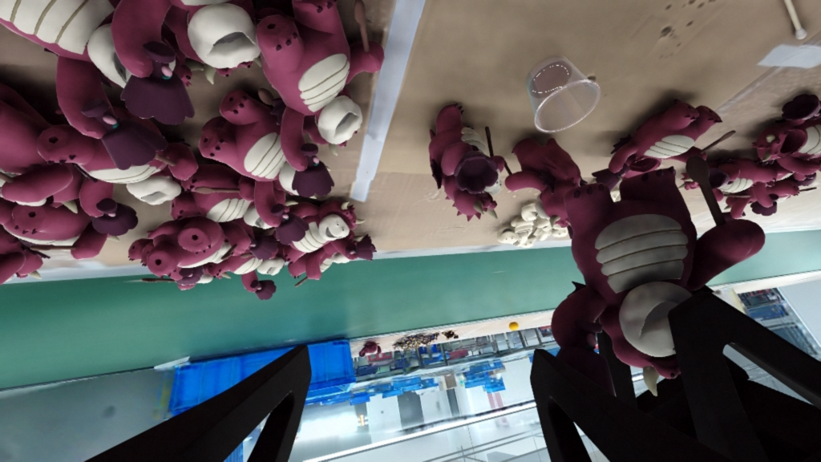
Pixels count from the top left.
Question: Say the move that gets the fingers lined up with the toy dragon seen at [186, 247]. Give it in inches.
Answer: Left 5.9 in / up 0.0 in.

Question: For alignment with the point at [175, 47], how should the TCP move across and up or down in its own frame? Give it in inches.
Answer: Left 4.2 in / up 4.2 in.

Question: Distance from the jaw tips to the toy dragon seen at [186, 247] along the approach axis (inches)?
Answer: About 3.6 in.

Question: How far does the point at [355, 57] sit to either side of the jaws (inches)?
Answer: Left 1.3 in.

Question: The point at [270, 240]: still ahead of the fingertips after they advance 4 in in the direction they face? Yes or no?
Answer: Yes.

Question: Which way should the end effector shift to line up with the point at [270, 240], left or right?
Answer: Left.

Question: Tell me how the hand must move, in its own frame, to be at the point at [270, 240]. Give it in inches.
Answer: Left 5.0 in / down 0.8 in / forward 6.1 in.

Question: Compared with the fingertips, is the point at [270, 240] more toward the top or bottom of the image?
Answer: Top.

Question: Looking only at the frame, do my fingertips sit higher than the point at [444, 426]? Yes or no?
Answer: Yes.

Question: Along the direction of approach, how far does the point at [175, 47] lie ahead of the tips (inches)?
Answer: About 2.5 in.

